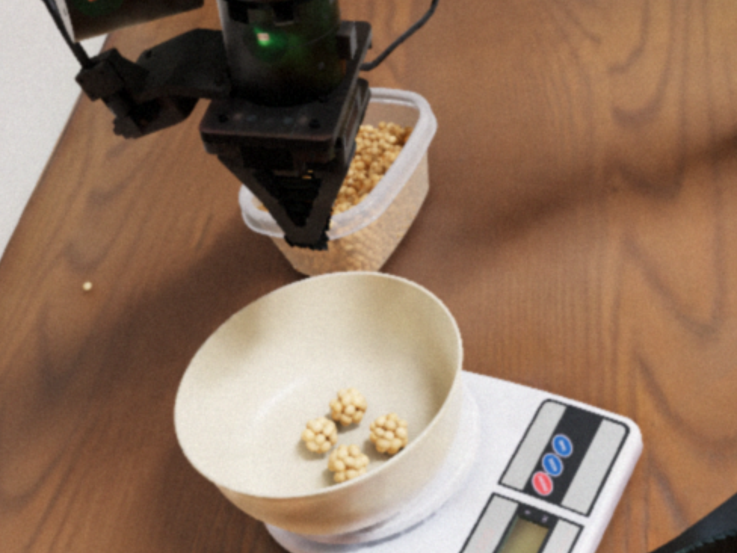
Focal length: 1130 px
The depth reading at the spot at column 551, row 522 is 62.3 cm.
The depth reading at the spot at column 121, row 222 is 98.6 cm.
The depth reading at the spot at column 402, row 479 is 59.1 cm.
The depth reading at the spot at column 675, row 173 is 83.7 cm.
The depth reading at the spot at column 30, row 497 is 77.1 cm.
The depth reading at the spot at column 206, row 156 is 102.8 cm.
